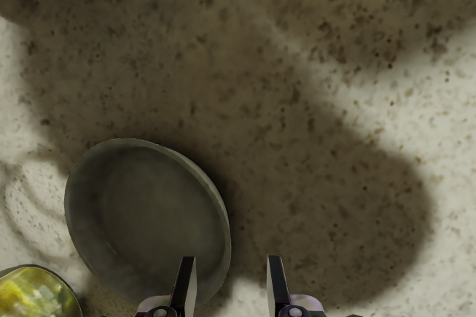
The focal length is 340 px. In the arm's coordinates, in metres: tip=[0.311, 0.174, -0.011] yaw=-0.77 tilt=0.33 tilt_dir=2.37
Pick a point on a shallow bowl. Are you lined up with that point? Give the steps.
Shallow bowl: pixel (141, 213)
Spot straight below the gripper: (267, 212)
Gap right in the image: about -0.098 m
Gap up in the image: about -0.013 m
Image right, in the arm's axes = (cos(yaw), sin(yaw)) = (cos(-0.77), sin(-0.77)) = (0.718, -0.696)
Image up, in the arm's axes = (-sin(yaw), cos(yaw)) = (0.696, 0.718)
Move = gap right * image right + gap up * image up = -0.098 * (0.718, -0.696) + (-0.013) * (0.696, 0.718) = (-0.079, 0.059) m
Target = tip + move = (0.311, 0.174) + (-0.079, 0.059) = (0.232, 0.233) m
Length of the move = sqrt((-0.079)^2 + 0.059^2) = 0.099 m
Lined up (within 0.02 m)? 0.099 >= 0.02, so no
